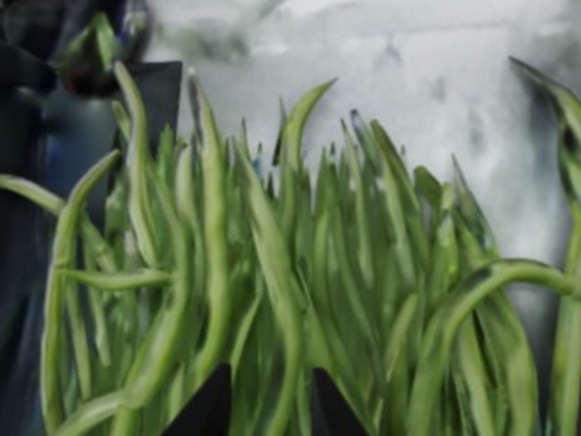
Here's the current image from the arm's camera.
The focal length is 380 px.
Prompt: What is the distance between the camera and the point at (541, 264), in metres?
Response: about 0.142 metres

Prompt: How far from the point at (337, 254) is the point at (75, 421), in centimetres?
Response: about 11.4 centimetres

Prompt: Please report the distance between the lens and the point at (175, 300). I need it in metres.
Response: about 0.130 metres

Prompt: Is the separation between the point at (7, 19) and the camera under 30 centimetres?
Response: yes

